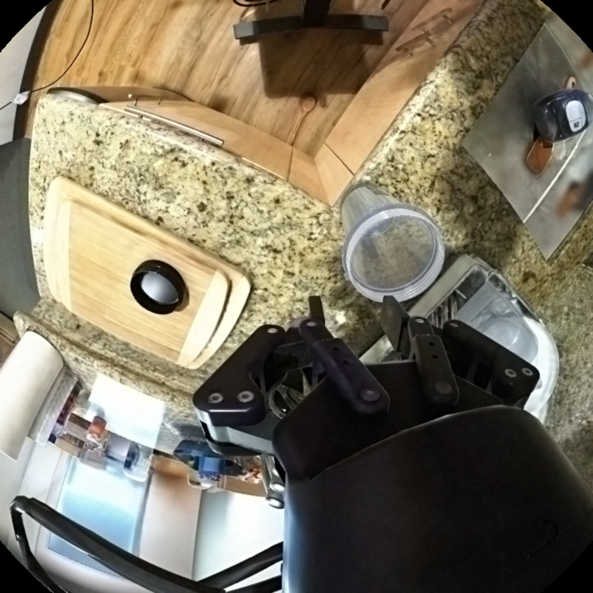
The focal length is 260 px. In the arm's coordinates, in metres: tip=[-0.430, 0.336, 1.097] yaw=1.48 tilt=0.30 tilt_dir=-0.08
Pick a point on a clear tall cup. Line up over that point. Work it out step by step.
Clear tall cup: pixel (387, 252)
Going straight down, the gripper lands at: (305, 141)
Offset right in the image ≈ 0.079 m
Offset up in the image ≈ -0.044 m
Image right, in the arm's axes = (cos(yaw), sin(yaw)) = (cos(1.48), sin(1.48)) = (0.091, 0.996)
Image up, in the arm's axes = (-sin(yaw), cos(yaw)) = (-0.996, 0.091)
Move = offset right × image right + offset up × image up = 0.079 × (0.091, 0.996) + (-0.044) × (-0.996, 0.091) = (0.051, 0.075) m
Goal = tip + move = (-0.430, 0.336) + (0.051, 0.075) = (-0.379, 0.411) m
Distance to move = √(0.051² + 0.075²) = 0.091 m
Lined up already (within 0.02 m)? 0.091 ≥ 0.02, so no
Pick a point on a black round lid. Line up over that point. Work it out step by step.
Black round lid: pixel (158, 294)
Going straight down, the gripper lands at: (305, 141)
Offset right in the image ≈ -0.275 m
Offset up in the image ≈ -0.141 m
Image right, in the arm's axes = (cos(yaw), sin(yaw)) = (cos(1.48), sin(1.48)) = (0.091, 0.996)
Image up, in the arm's axes = (-sin(yaw), cos(yaw)) = (-0.996, 0.091)
Move = offset right × image right + offset up × image up = -0.275 × (0.091, 0.996) + (-0.141) × (-0.996, 0.091) = (0.115, -0.287) m
Goal = tip + move = (-0.430, 0.336) + (0.115, -0.287) = (-0.315, 0.049) m
Distance to move = √(0.115² + (-0.287)²) = 0.309 m
Lined up already (within 0.02 m)? 0.309 ≥ 0.02, so no
